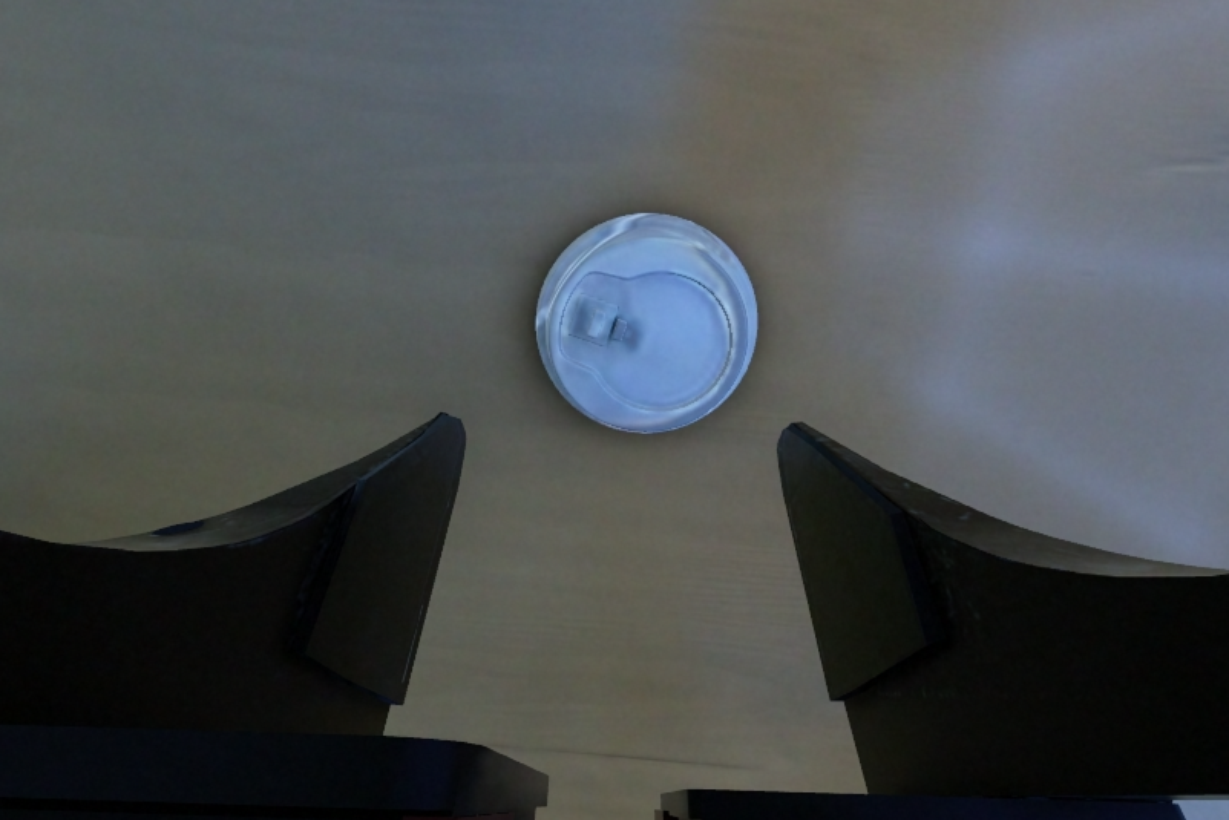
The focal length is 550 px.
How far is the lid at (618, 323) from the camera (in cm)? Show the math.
Physical size: about 7.8 cm
Edges: (536, 323), (756, 323)
Apparent size = 756 - 536 = 220 px
Distance = focal length * physical size / apparent size = 550 * 7.8 / 220 = 19.5 cm
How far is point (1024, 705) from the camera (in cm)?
6.4
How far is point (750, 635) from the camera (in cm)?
24.9
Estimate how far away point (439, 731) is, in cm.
27.5
